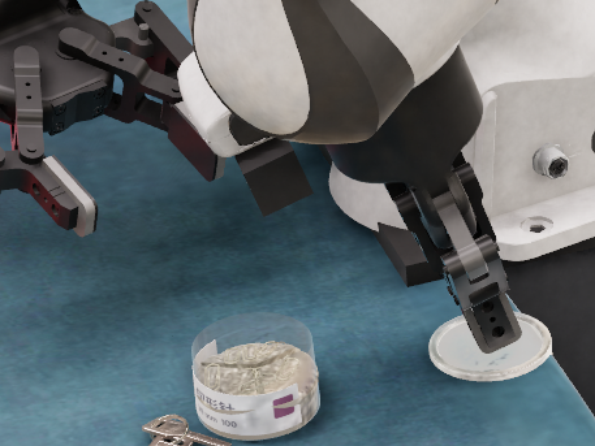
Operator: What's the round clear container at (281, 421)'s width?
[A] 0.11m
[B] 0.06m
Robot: [B] 0.06m
